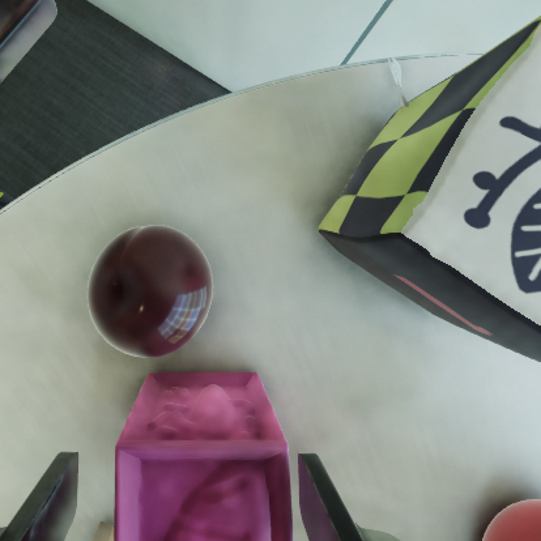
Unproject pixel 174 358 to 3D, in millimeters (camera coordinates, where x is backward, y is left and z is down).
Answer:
(-155, 54, 40)

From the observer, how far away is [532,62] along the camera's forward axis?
0.089 metres

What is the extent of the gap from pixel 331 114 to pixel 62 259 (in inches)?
6.58

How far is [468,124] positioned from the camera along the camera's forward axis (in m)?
0.090

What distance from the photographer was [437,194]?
0.296 ft

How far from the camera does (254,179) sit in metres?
0.154

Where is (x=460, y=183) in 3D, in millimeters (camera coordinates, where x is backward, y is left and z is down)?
(-91, -48, -27)

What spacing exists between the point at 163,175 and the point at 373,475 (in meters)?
0.181

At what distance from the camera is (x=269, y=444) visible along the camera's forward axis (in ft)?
0.365

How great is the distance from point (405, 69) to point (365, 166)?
0.275 ft

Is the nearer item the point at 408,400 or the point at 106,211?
the point at 106,211

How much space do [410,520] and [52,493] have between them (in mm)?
165

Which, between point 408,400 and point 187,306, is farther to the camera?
point 408,400

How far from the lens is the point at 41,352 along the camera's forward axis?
0.139 meters

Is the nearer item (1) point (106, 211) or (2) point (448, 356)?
(1) point (106, 211)

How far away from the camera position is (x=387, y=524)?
0.613 ft

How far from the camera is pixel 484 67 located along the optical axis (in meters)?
0.101
